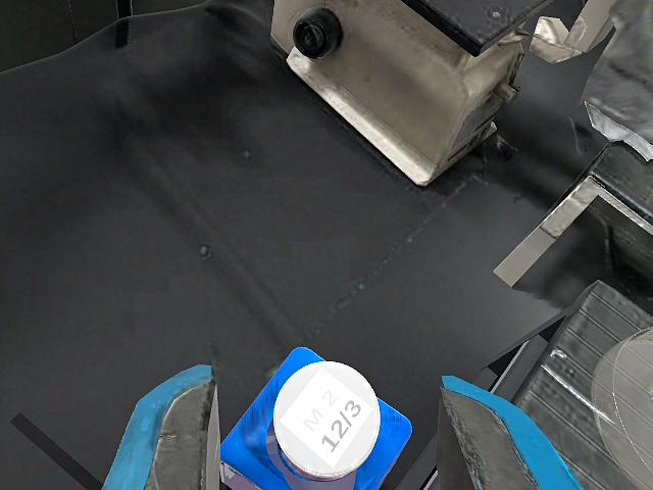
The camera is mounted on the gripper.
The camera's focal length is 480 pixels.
Operator: Estimate depth: the spot at pixel column 146, row 321. In m, please. Round it.
Robot: About 0.39 m.
Operator: Estimate depth: the spot at pixel column 412, row 354. In m, please. Round it.
Robot: About 0.41 m.
Operator: Estimate depth: the spot at pixel column 612, row 230. In m, please. Round it.
Robot: About 0.52 m.
Operator: Estimate depth: the spot at pixel column 335, row 170. In m, please. Round it.
Robot: About 0.50 m.
Operator: Estimate depth: the spot at pixel column 8, row 347. In m, please. Round it.
Robot: About 0.36 m.
Operator: Estimate depth: the spot at pixel column 184, row 112. In m, please. Round it.
Robot: About 0.50 m.
Operator: Depth estimate for the spot at pixel column 395, row 304, please. In m, please. Round it.
Robot: About 0.43 m.
Operator: Find the distance between the spot at pixel column 412, row 354 and the spot at pixel column 146, row 321. In m, please. Round it.
Robot: About 0.22 m.
